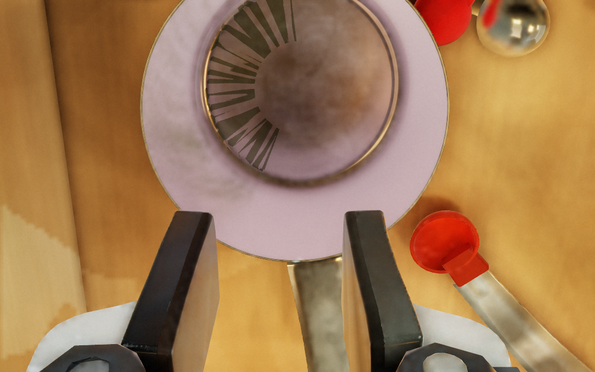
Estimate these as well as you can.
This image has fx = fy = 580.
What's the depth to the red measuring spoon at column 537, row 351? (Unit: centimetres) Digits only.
22.9
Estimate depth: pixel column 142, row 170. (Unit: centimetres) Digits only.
21.2
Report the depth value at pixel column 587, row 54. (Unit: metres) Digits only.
0.193
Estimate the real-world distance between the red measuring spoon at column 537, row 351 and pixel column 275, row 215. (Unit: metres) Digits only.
0.121
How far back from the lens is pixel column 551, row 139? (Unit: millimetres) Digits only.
204
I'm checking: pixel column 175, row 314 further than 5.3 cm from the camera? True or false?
True
